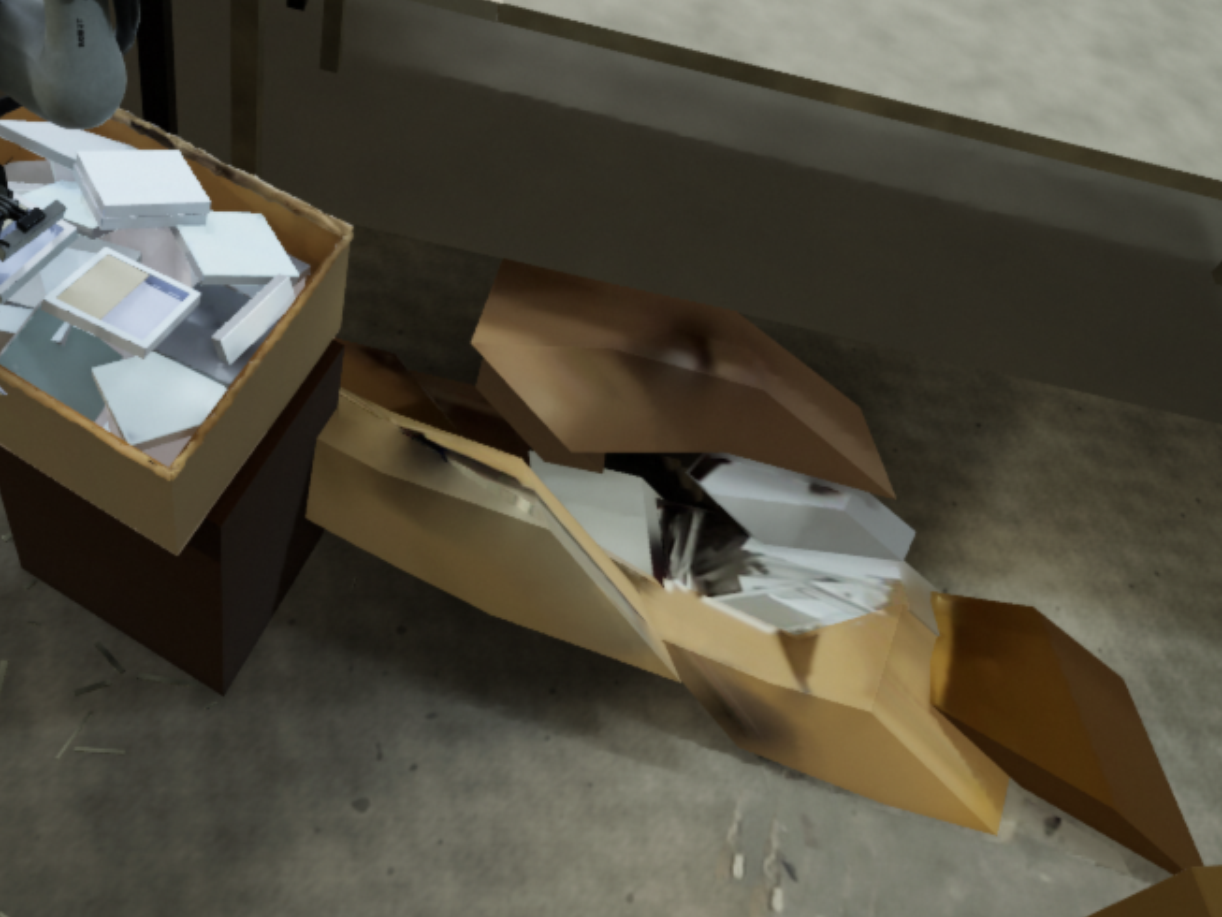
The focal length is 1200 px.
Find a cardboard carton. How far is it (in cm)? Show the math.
Pixel: (579, 380)
Endpoints: (676, 452), (709, 305)
Size in pixels = √((709 − 676)² + (452 − 305)²) = 151 px
True size ≈ 23.4 cm
Distance = focal length × true size / size in pixels = 1200 × 23.4 / 151 = 186.0 cm
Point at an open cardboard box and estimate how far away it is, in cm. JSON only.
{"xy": [878, 738], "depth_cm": 178.6}
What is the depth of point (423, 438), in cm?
167.5
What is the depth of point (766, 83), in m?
1.487
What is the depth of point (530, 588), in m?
1.695
